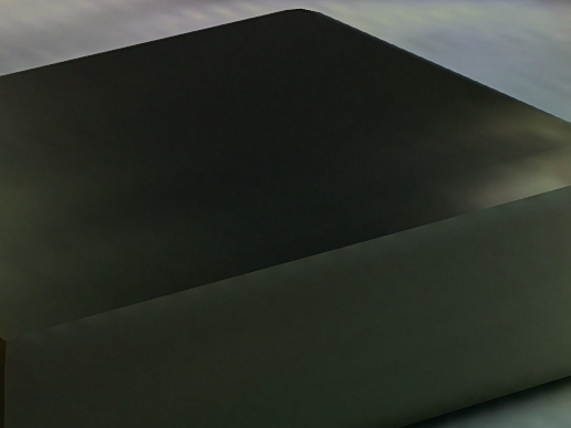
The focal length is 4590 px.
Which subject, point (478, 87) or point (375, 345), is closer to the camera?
point (375, 345)

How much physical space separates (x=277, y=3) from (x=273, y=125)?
0.145 metres

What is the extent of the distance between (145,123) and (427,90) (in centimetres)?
4.3

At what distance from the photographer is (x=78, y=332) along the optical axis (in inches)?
22.46

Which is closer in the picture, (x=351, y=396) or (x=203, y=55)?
(x=351, y=396)

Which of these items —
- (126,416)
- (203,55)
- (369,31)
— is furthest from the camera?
(369,31)

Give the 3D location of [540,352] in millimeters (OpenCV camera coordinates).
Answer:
(35, 19, 624)

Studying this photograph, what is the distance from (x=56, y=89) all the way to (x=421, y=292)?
0.068 m

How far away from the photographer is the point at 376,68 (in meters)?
0.656

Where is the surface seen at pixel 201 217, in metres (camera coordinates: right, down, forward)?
(-0.011, 0.000, 0.600)

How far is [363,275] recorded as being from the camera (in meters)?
0.598

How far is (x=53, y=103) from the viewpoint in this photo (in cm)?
63.8

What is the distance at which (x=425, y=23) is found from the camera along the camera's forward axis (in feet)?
2.524

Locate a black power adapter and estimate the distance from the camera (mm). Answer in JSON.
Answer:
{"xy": [308, 309], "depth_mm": 593}

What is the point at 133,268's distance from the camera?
22.96 inches

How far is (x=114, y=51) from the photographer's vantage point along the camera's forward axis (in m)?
0.659

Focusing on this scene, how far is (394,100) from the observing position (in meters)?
0.644
